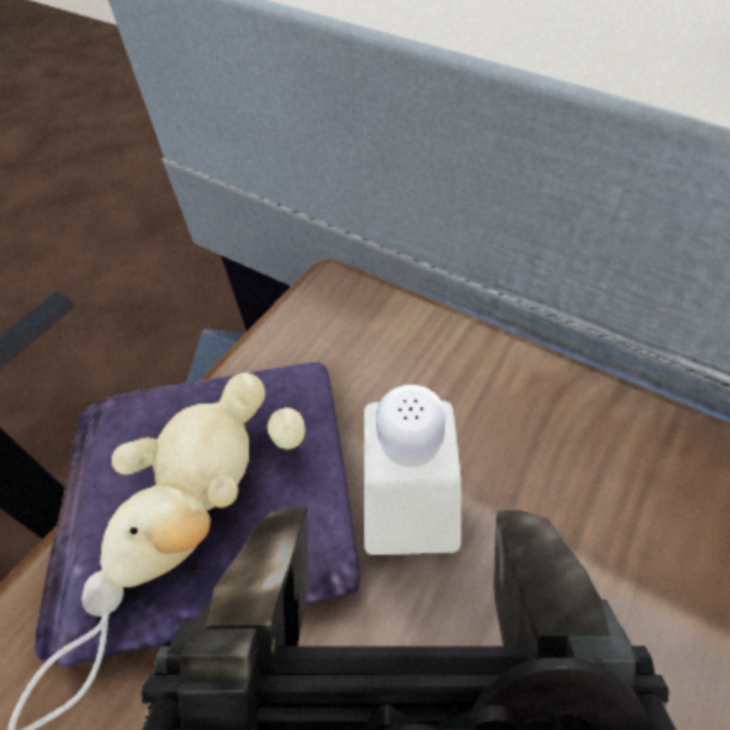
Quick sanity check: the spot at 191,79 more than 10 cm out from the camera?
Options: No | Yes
Yes
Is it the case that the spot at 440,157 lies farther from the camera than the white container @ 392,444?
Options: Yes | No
Yes
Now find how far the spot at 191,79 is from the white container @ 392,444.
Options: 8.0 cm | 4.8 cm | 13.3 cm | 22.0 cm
22.0 cm
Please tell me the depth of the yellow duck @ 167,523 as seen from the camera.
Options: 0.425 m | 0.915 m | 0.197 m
0.197 m
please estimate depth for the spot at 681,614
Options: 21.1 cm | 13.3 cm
21.1 cm
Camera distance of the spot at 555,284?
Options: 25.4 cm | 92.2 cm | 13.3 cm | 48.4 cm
25.4 cm
